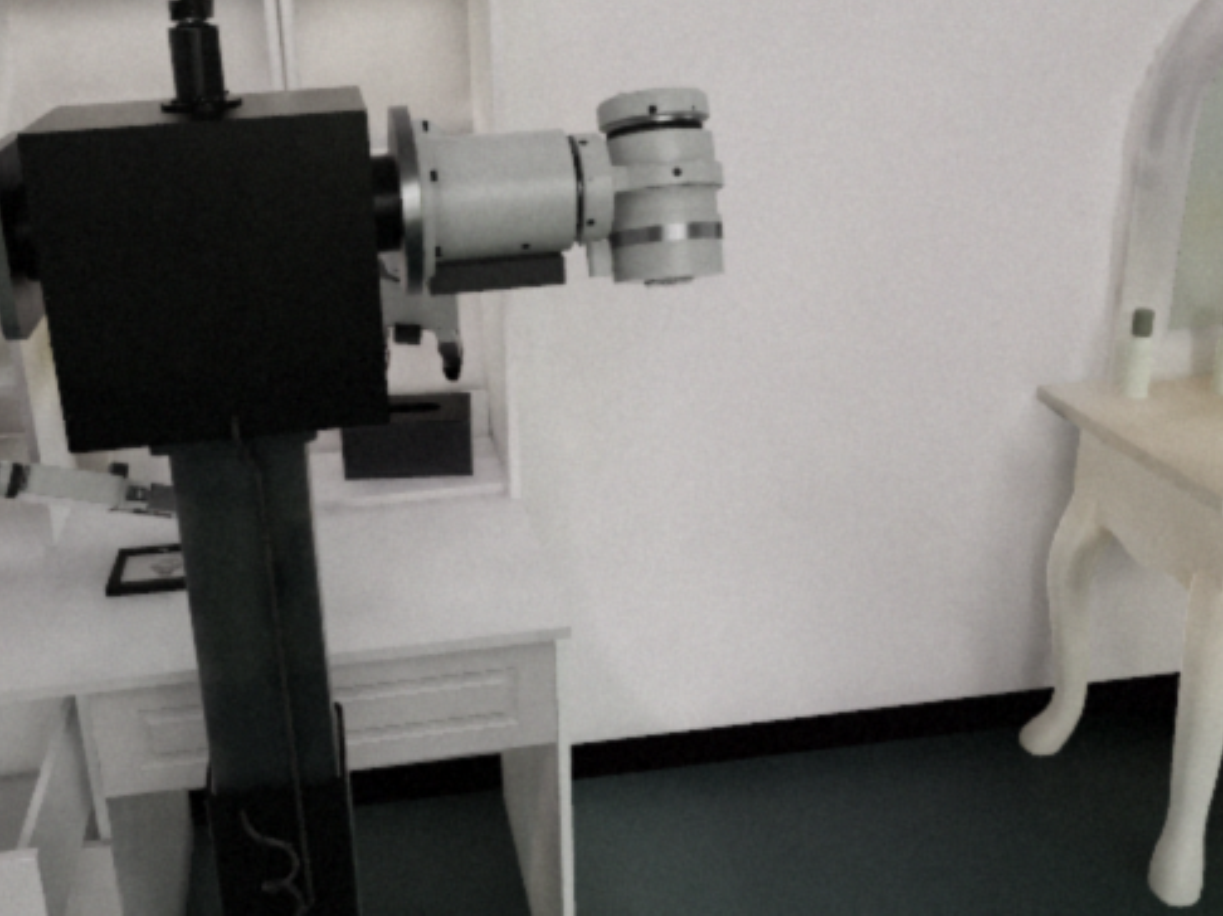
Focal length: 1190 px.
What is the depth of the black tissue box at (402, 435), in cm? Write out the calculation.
Physical span ≈ 21.1 cm
Edge pixels: (340, 438), (472, 433)
Span in the image = √((472 − 340)² + (438 − 433)²) = 132 px
Depth = focal length × physical span ÷ span in the image = 1190 × 21.1 ÷ 132 = 190.2 cm
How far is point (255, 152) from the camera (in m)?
0.976
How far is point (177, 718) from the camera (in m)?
1.490
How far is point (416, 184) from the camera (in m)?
1.002
